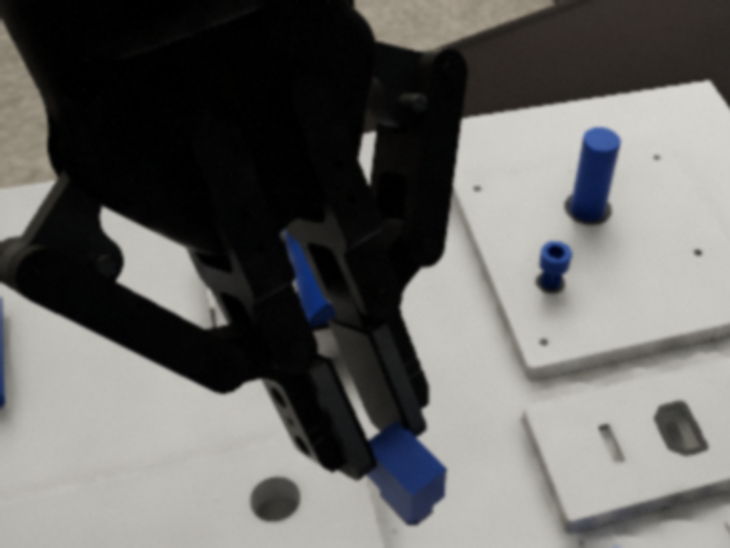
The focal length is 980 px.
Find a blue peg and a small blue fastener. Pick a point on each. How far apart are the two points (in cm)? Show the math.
Blue peg: at (597, 164), depth ≈ 41.4 cm
Small blue fastener: at (557, 265), depth ≈ 39.6 cm
Offset in the image plane ≈ 4.6 cm
Depth offset = 41.4 − 39.6 = 1.8 cm
Distance = √(offset in the image plane² + depth offset²) = √(4.6² + 1.8²) = 4.9 cm
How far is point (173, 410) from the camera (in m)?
0.370
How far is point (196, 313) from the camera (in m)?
0.401
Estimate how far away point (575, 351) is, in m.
0.391
